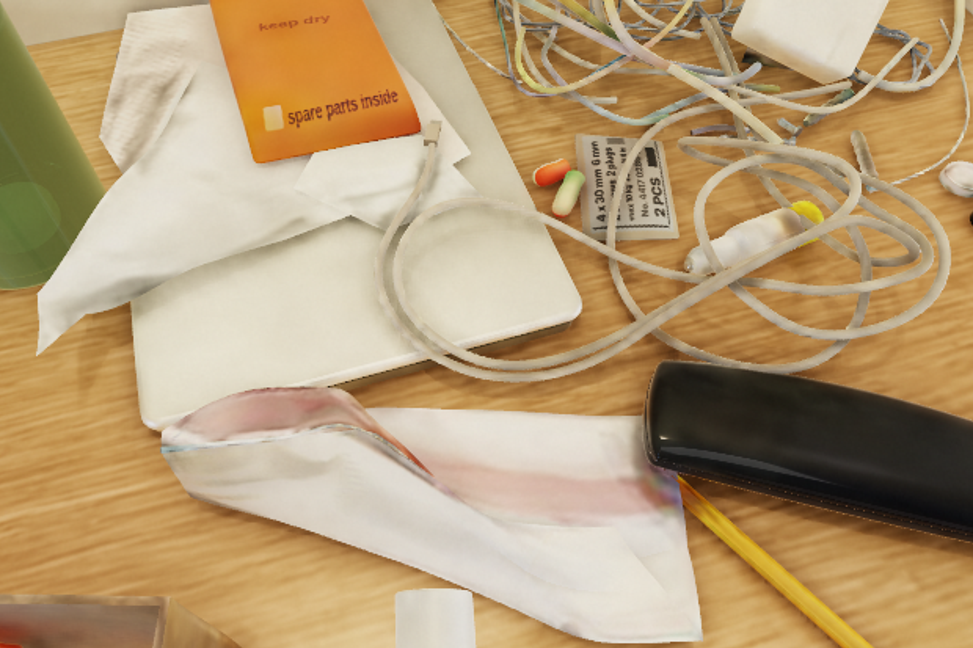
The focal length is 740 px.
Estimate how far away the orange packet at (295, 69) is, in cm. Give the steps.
Real size ≈ 9.5 cm
Opposite edges: (230, 83), (389, 51)
Size in pixels = sqrt((389 - 230)^2 + (83 - 51)^2) = 162 px
Distance = focal length * real size / size in pixels = 740 * 9.5 / 162 = 43.4 cm
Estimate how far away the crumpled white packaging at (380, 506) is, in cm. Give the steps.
Real size ≈ 20.9 cm
Opposite edges: (185, 488), (685, 535)
Size in pixels = sqrt((685 - 185)^2 + (535 - 488)^2) = 502 px
Distance = focal length * real size / size in pixels = 740 * 20.9 / 502 = 30.8 cm
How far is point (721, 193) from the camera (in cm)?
41.4
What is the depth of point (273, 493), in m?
0.307
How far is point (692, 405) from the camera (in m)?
0.315
